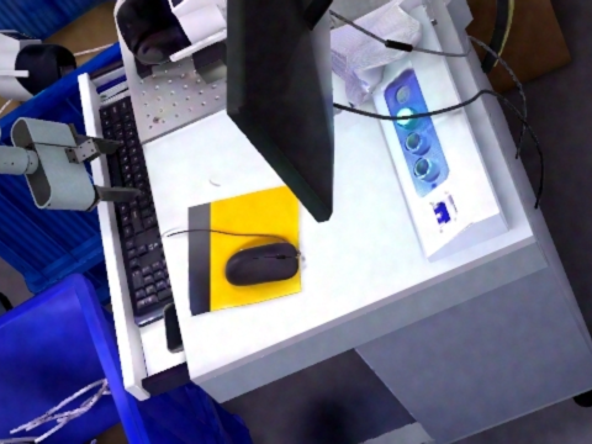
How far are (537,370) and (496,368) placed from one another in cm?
9.0

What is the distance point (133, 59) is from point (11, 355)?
558 millimetres

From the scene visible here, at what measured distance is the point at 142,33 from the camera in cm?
226.8

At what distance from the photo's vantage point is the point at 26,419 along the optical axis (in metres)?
2.596

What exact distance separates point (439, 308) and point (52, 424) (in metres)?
0.914

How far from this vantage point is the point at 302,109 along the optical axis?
176.2 centimetres

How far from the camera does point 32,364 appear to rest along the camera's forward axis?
8.117 feet

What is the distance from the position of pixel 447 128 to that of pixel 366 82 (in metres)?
0.166

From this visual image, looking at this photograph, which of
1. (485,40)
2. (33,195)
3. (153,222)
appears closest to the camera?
(33,195)

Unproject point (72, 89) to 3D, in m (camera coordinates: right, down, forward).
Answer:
(-0.424, -0.251, 2.639)

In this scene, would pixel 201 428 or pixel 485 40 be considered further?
pixel 485 40

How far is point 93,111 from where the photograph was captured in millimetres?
2443

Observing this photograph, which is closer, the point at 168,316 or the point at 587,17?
the point at 168,316

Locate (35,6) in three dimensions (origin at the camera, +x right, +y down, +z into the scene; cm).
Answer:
(-62.0, -51.2, 331.6)

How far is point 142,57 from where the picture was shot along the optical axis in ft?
7.560

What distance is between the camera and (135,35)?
2271 millimetres

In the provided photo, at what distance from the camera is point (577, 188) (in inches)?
112.97

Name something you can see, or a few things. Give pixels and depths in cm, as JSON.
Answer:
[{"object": "keyboard tray", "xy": [169, 373], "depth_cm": 213.7}, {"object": "white button control box", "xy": [459, 207], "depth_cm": 197.1}, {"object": "black block", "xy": [216, 62], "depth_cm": 227.4}, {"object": "monitor", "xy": [284, 122], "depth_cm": 172.6}, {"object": "black mouse", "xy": [275, 265], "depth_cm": 207.5}]
